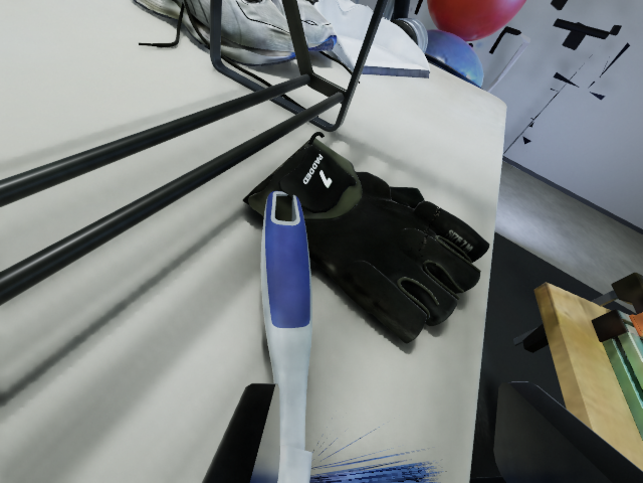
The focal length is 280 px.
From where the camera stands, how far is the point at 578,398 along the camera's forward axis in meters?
0.364

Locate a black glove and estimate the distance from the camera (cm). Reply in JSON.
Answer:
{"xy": [412, 260], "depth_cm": 18.9}

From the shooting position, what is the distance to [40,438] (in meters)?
0.104

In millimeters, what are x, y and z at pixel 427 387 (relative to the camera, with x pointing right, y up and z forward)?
(60, -82, 159)

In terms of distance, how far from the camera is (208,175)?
15.5 cm

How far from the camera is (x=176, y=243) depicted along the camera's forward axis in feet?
0.565

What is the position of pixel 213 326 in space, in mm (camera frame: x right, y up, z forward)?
(-56, -44, 147)

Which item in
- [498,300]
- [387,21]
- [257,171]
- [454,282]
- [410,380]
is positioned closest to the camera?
[410,380]

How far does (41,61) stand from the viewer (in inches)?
9.91

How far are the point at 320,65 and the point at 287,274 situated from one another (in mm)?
441

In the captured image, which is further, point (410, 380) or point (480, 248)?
point (480, 248)

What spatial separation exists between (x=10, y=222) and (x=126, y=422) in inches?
5.01

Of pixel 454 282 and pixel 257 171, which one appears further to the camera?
pixel 257 171

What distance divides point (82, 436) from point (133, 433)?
1.7cm

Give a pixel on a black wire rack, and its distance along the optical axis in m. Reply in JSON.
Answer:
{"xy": [44, 267], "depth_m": 0.100}

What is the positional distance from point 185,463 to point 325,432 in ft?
0.193

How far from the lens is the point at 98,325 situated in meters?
0.132

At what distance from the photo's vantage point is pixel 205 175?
154mm

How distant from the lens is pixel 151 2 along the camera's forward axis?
1.260 ft
